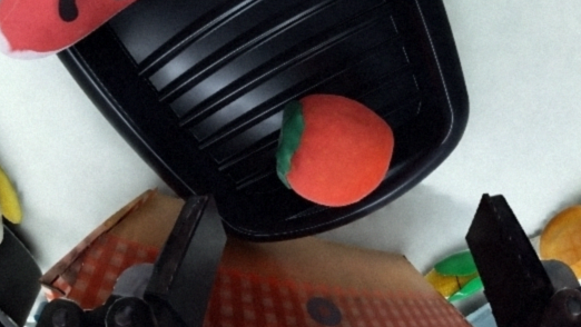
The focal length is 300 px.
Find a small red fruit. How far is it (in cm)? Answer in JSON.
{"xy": [316, 162], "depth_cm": 11.6}
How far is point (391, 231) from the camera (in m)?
0.230
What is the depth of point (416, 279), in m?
0.218
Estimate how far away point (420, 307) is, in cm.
18.1
